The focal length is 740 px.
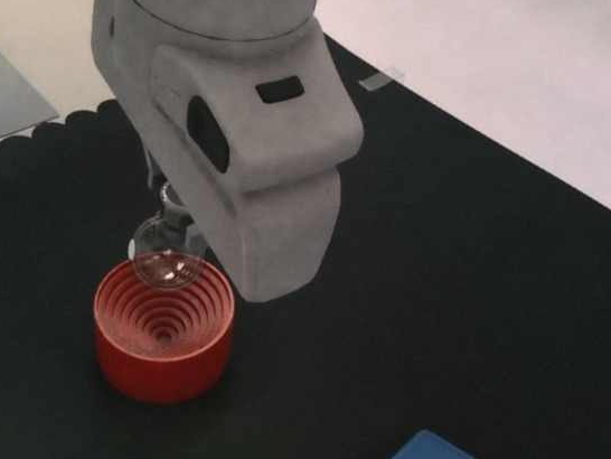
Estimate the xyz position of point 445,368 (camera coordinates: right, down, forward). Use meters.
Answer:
(0.106, 0.105, 0.566)

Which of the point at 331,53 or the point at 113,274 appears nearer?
the point at 113,274

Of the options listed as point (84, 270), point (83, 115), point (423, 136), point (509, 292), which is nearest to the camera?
point (84, 270)

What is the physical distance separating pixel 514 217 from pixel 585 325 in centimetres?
12.5

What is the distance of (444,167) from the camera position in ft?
2.411

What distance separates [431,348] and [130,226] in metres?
0.265

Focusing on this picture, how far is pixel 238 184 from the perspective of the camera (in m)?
0.299

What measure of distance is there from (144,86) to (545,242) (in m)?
0.464

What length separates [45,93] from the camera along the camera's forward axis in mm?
726

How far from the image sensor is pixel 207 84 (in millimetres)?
297

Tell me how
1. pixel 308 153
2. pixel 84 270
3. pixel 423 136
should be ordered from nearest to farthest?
1. pixel 308 153
2. pixel 84 270
3. pixel 423 136

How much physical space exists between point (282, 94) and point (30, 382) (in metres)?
0.312

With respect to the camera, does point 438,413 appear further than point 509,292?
No

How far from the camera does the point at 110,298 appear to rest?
0.516m

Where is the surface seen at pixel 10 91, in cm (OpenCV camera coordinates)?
(-28.9, -13.5, 71.7)

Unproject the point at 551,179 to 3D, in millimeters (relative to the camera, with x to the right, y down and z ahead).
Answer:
(245, -50, 746)

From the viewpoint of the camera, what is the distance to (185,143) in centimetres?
36.8

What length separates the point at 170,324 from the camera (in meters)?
0.540

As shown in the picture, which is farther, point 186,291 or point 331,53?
point 331,53

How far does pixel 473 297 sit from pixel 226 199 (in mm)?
331

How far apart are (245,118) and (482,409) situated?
34.0 centimetres

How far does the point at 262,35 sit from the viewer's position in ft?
0.982

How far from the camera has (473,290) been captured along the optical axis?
0.626 meters
